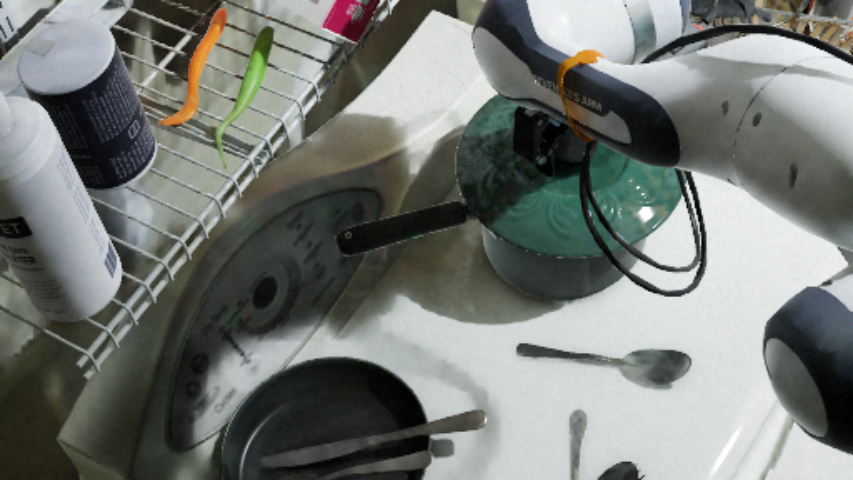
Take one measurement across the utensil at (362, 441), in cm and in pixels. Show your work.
Physical span ≈ 23.3 cm
Opposite edges: (258, 463), (486, 417)
Span in the image = √((486 - 258)² + (463 - 417)²) = 233 px
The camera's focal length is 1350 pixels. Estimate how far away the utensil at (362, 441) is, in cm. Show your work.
Distance from the camera = focal length · physical span / span in the image = 1350 · 23.3 / 233 = 135.0 cm
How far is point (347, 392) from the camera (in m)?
1.395
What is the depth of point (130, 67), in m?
1.527
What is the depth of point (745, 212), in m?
1.491
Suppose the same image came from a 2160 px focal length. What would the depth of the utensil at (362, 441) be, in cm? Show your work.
Distance from the camera = focal length · physical span / span in the image = 2160 · 23.3 / 233 = 216.0 cm
